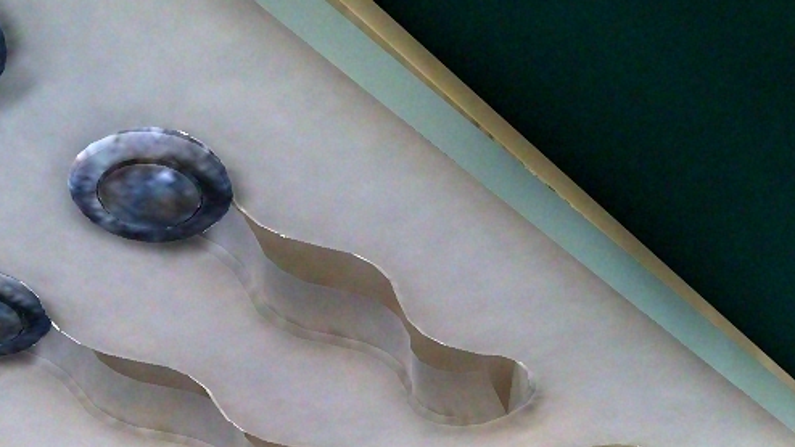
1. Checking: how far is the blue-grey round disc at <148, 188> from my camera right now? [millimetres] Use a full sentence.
Relative to the camera, the blue-grey round disc at <148, 188> sits at a depth of 100 mm.
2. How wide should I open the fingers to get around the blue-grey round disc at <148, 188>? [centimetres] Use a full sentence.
Measured across, the blue-grey round disc at <148, 188> comes to 1.2 cm.
